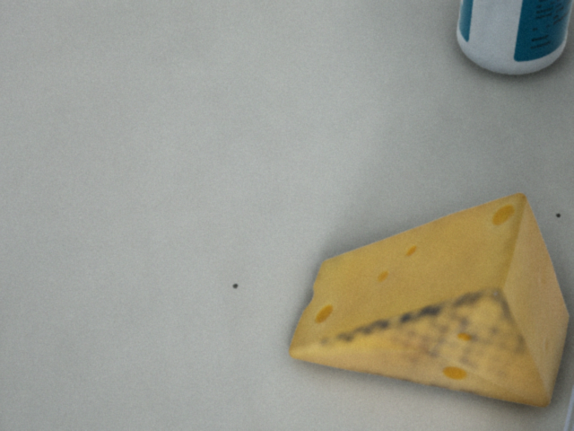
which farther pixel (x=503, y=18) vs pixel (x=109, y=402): pixel (x=503, y=18)
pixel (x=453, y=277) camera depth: 27.2 centimetres
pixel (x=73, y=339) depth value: 31.2 centimetres
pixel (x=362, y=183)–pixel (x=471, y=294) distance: 8.7 centimetres
